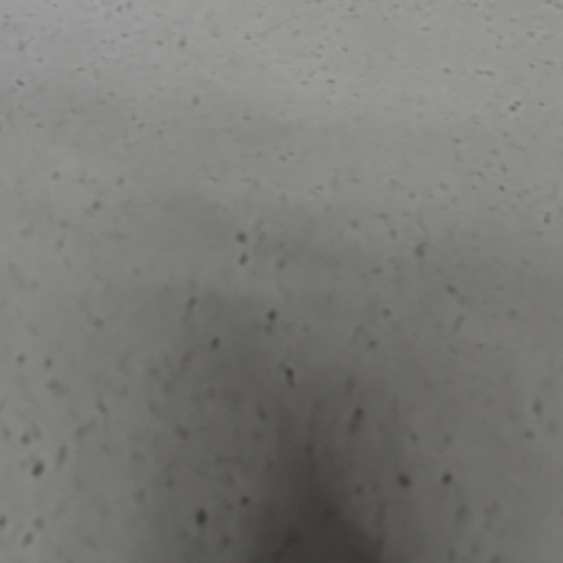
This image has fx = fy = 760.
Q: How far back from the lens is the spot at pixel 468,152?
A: 188 millimeters.
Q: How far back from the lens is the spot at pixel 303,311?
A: 176 millimeters.
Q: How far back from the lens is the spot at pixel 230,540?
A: 161 millimeters.
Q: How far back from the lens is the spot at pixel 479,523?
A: 160 millimeters.
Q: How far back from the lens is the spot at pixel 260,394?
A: 171 millimeters.
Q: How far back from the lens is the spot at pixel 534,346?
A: 171 millimeters.
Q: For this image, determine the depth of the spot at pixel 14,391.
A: 173 millimeters.
